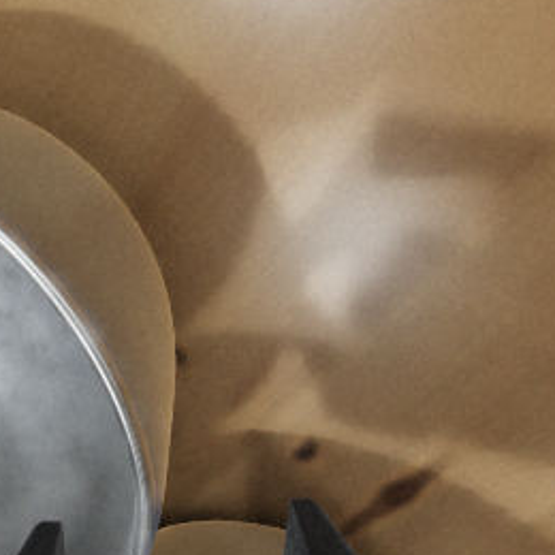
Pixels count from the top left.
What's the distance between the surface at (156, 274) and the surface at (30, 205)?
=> 3.6 centimeters
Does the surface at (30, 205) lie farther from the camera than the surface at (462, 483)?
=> no
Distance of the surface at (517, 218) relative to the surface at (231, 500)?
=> 10.3 centimeters
